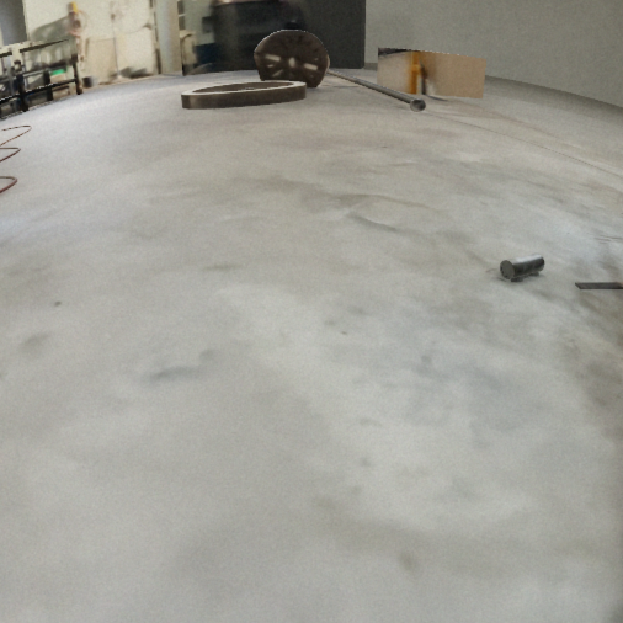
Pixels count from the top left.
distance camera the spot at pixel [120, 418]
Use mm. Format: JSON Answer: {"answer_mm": 486}
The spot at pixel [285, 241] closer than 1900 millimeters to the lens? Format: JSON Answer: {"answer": true}
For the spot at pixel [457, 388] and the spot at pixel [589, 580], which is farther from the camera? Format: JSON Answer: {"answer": "spot at pixel [457, 388]"}
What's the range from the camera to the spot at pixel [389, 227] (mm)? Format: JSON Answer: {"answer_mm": 924}
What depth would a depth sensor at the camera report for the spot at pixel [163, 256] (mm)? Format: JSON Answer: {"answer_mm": 832}
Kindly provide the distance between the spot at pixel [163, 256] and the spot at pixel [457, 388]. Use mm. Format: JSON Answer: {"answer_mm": 553}
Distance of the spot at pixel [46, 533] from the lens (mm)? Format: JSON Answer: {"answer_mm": 358}
